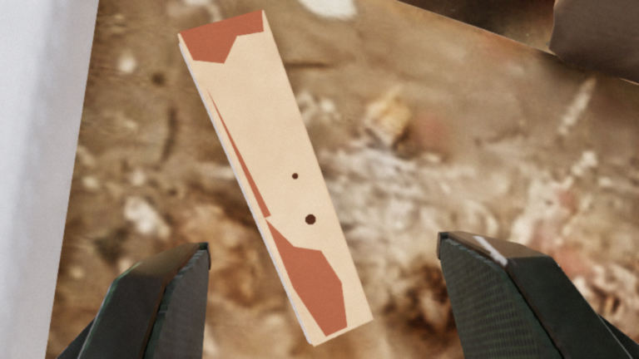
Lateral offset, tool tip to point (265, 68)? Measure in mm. Just about 12 mm left.
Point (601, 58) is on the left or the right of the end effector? Hmm, right.
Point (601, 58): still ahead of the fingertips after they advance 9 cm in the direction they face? no
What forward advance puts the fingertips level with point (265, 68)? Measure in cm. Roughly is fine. Point (265, 68) is 3 cm ahead.
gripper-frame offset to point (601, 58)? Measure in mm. You'd move 71 mm right, 28 mm up and 42 mm forward.
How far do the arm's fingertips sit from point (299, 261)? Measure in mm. 11 mm.
